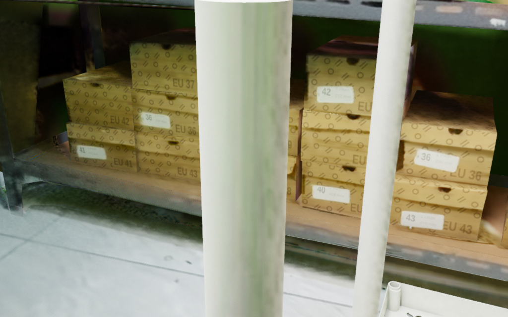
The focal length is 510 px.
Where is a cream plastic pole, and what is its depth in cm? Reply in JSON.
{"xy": [376, 210], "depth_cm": 26.6}
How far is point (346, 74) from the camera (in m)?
0.863
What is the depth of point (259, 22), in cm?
7.2
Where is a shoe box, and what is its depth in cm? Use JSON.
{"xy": [443, 147], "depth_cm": 85.4}
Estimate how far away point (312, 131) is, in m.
0.930
